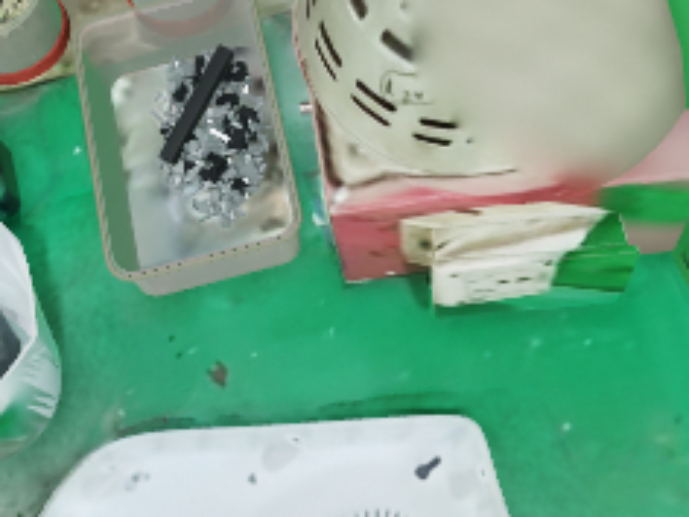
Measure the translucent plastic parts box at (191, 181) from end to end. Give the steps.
Physical size ~ 19.1 cm
Edges: (152, 3), (214, 282)
Apparent size = sqrt((214 - 152)**2 + (282 - 3)**2) = 286 px
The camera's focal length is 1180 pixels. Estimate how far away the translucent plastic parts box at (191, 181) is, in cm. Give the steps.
Depth = focal length * physical size / apparent size = 1180 * 19.1 / 286 = 78.8 cm
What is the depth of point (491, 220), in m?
0.662
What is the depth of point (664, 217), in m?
0.677
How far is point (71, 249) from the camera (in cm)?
79.4
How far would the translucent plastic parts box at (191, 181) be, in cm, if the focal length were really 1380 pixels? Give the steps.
Depth = focal length * physical size / apparent size = 1380 * 19.1 / 286 = 92.2 cm
